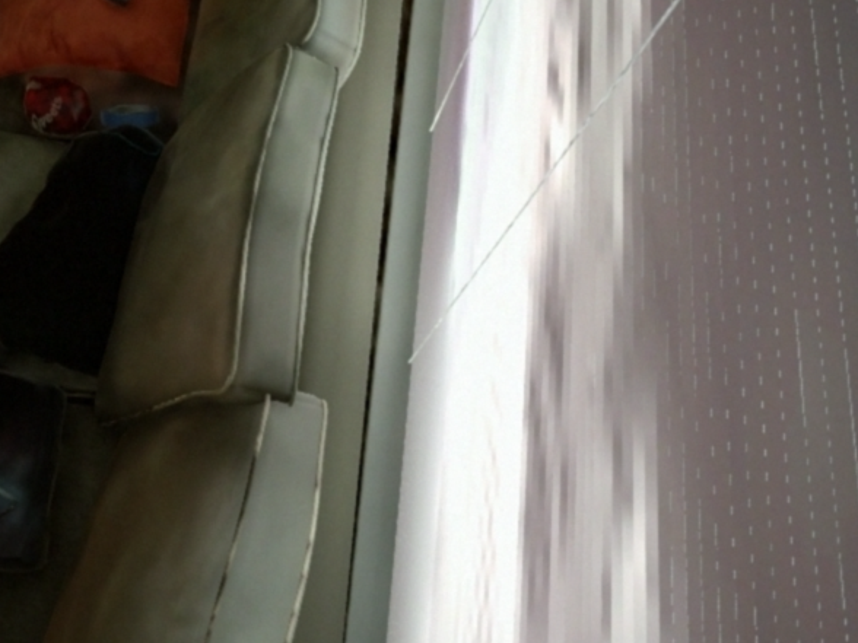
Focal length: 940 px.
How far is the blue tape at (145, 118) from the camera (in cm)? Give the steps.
True size ≈ 10.6 cm
Edges: (101, 115), (159, 115)
Apparent size = 159 - 101 = 58 px
Depth = focal length × true size / apparent size = 940 × 10.6 / 58 = 171.8 cm
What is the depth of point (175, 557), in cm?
121.1
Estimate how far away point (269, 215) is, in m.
1.31
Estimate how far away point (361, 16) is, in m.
1.50
